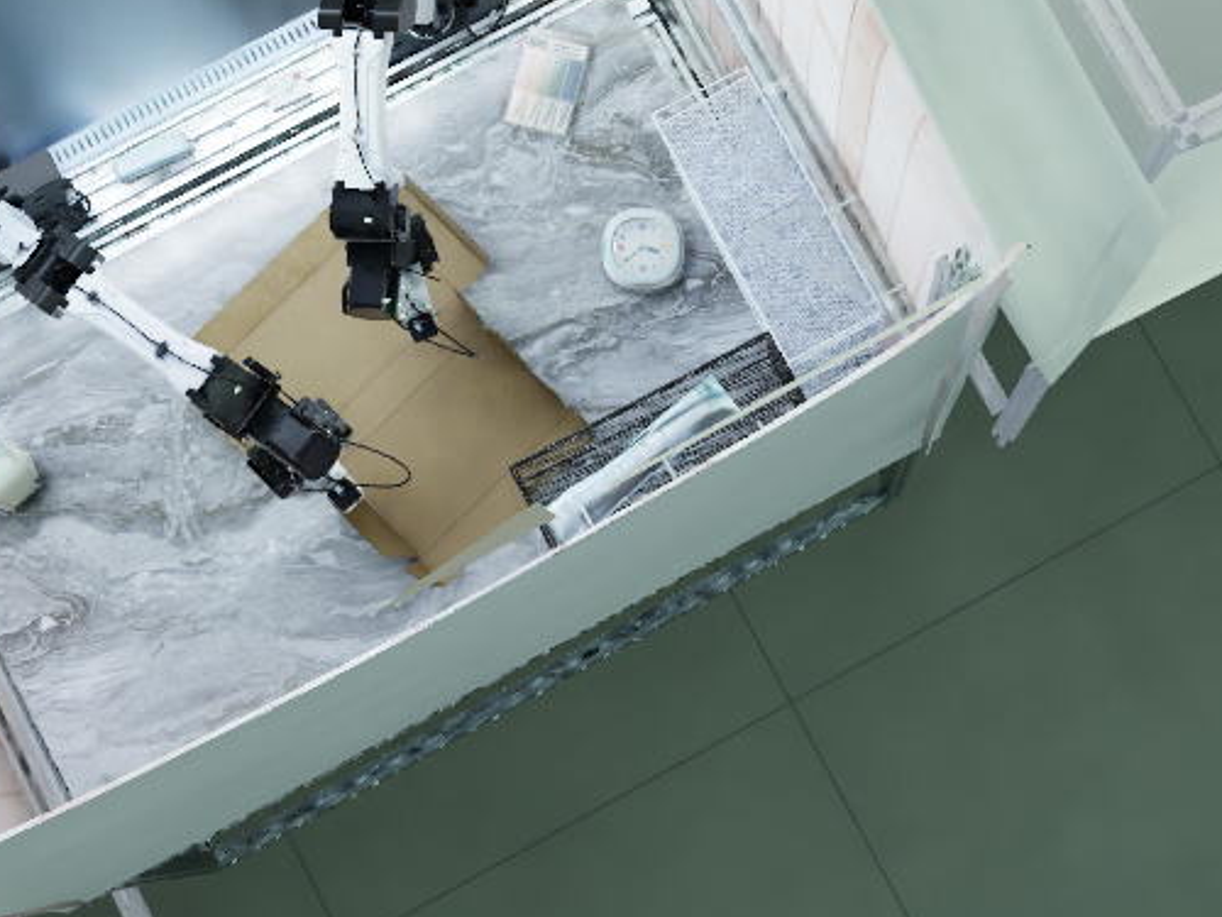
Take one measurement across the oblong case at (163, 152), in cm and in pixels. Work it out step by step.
Actual span ≈ 10.7 cm
Endpoints: (115, 174), (192, 140)
Apparent span = √((192 - 115)² + (174 - 140)²) = 84 px
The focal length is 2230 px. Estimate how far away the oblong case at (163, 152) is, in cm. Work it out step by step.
Distance = focal length × actual span / apparent span = 2230 × 10.7 / 84 = 284.1 cm
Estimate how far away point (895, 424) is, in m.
2.579
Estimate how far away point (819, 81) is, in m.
2.372
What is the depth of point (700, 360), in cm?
287.3
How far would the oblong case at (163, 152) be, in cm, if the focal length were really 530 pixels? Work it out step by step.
Distance = focal length × actual span / apparent span = 530 × 10.7 / 84 = 67.5 cm
